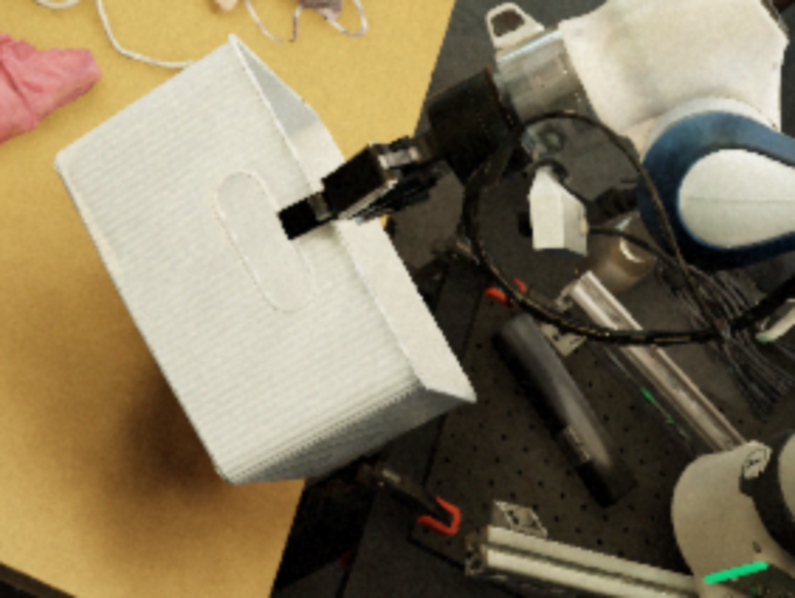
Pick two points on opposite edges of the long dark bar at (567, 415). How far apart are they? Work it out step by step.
Actual span ≈ 19.9 cm
Edges: (506, 324), (622, 498)
Span in the image = √((622 - 506)² + (498 - 324)²) = 209 px
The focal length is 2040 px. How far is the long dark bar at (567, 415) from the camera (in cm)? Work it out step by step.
Depth = focal length × actual span / span in the image = 2040 × 19.9 / 209 = 194.2 cm
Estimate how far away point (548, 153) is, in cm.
135.8
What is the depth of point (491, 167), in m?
1.34
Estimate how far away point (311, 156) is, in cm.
180.6
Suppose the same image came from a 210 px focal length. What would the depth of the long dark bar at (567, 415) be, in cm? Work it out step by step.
Depth = focal length × actual span / span in the image = 210 × 19.9 / 209 = 20.0 cm
